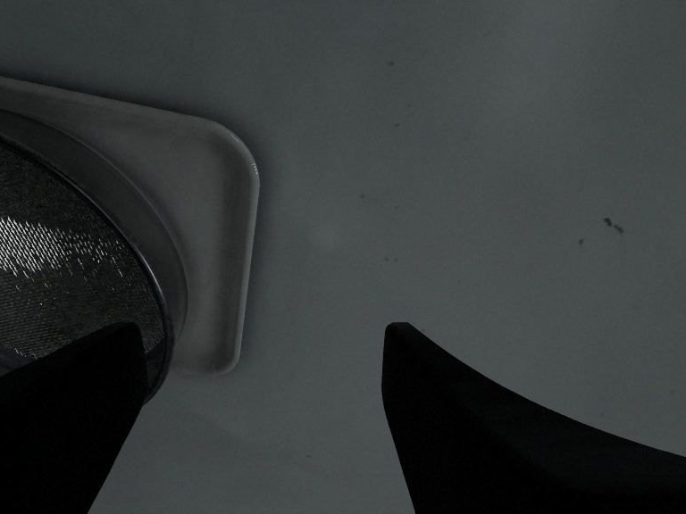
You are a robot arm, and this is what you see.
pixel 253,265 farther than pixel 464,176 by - 1.4 inches
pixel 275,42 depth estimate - 7.2 inches
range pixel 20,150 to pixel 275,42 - 4.8 inches
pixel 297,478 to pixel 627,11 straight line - 16.3 inches
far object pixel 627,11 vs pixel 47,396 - pixel 627,11
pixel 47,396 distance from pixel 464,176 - 7.9 inches
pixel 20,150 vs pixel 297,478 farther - pixel 297,478
